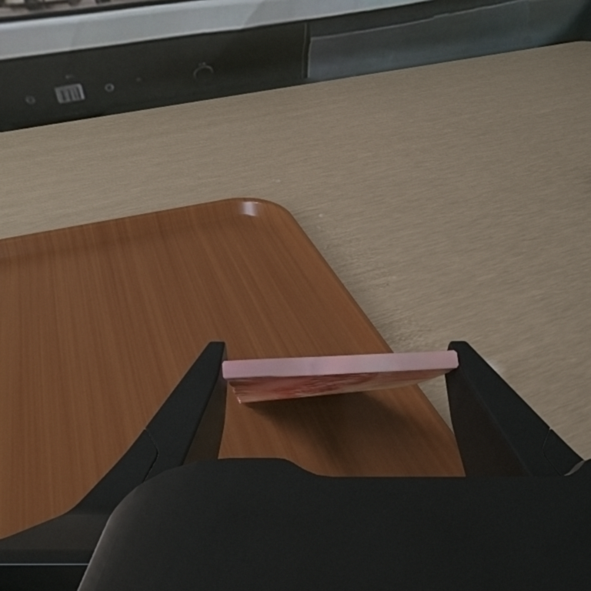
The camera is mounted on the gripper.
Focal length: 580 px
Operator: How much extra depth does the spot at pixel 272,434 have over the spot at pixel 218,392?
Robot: 13.6 cm
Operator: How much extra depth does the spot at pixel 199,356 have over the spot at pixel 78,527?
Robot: 4.9 cm
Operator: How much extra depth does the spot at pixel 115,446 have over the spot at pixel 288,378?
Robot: 13.0 cm
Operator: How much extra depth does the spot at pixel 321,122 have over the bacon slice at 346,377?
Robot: 44.7 cm
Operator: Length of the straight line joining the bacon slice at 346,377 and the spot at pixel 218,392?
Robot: 3.1 cm
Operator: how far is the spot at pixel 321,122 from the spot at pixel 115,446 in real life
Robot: 42.0 cm
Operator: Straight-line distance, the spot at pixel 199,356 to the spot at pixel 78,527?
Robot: 5.5 cm
